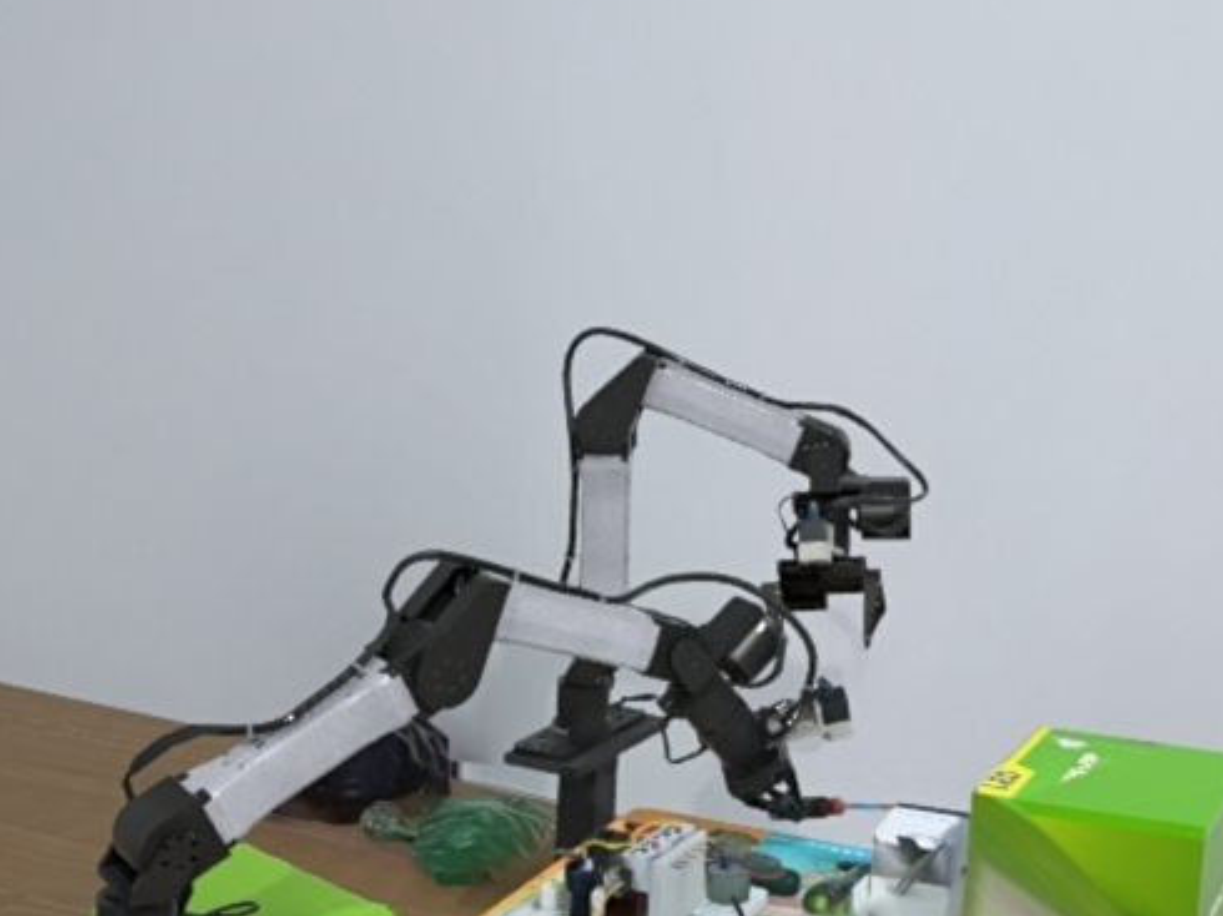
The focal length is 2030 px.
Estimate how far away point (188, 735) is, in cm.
171.6
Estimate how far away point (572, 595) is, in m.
1.89
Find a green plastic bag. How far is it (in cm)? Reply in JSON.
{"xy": [477, 839], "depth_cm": 272.5}
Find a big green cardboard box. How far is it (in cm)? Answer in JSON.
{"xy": [1116, 857], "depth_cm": 179.2}
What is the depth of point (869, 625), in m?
2.22
